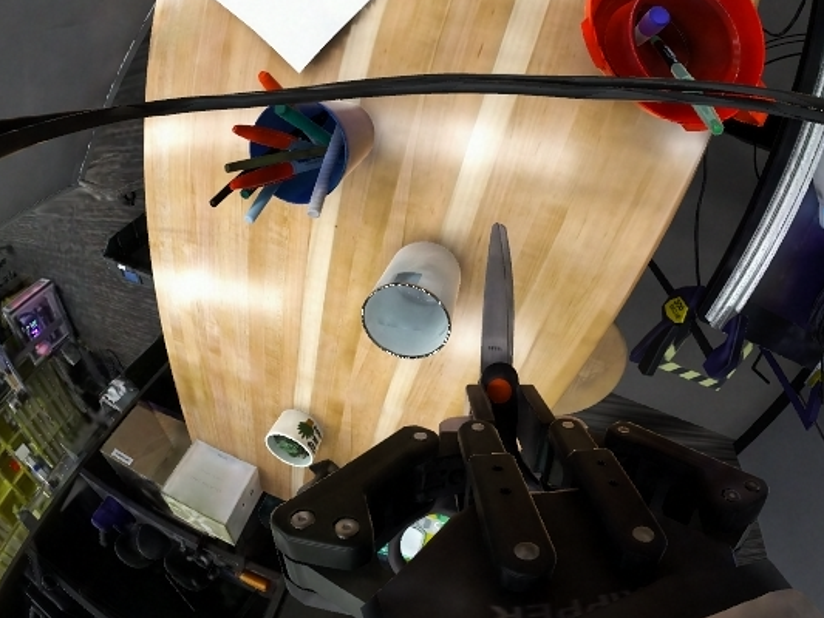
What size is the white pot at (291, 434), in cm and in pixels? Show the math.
Actual span ≈ 7.7 cm
Edges: (272, 426), (318, 449)
Span in the image = √((318 − 272)² + (449 − 426)²) = 51 px
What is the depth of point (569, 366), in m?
0.425
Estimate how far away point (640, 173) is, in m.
0.294
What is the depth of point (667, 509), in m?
0.094
